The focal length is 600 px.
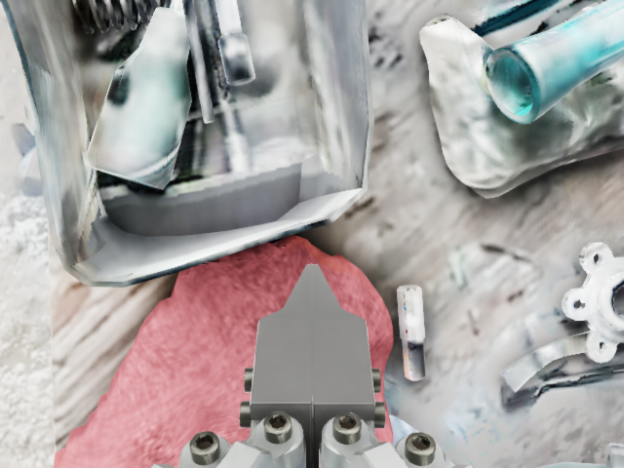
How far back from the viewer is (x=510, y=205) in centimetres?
32.8

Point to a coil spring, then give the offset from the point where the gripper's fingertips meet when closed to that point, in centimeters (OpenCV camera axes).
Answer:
(124,8), offset (-8.4, -11.0, 9.3)

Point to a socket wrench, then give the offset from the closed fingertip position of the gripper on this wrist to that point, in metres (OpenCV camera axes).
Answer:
(242,72), offset (-0.033, -0.085, 0.107)

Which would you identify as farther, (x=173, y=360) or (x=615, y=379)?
(x=615, y=379)

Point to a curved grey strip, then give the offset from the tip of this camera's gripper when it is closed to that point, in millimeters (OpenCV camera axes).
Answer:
(590, 343), offset (153, 51, 155)

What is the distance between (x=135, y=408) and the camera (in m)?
0.28

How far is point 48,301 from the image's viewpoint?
1027 millimetres

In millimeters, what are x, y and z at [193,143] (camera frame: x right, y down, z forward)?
(-58, -44, 293)

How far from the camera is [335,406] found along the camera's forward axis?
4.62 inches

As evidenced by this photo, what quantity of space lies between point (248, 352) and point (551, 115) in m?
0.19

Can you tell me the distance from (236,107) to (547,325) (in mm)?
206

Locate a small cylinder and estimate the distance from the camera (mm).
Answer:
[412, 326], 308 mm

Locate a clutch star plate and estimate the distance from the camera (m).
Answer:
[596, 293], 0.332 m

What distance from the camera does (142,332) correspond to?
0.28 meters

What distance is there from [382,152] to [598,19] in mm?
114

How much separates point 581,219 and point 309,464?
26.4 cm

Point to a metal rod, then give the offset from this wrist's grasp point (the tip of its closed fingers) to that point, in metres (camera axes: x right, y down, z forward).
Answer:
(186, 5), offset (-0.055, -0.110, 0.090)

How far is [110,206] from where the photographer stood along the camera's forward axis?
11.34 inches

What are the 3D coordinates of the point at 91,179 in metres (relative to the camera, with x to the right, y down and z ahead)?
(-0.100, -0.024, 0.273)

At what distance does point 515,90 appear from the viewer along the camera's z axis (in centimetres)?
27.9

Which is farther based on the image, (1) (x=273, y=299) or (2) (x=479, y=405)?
(2) (x=479, y=405)

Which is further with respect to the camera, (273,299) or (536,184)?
(536,184)

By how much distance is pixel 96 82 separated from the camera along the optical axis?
11.19 inches
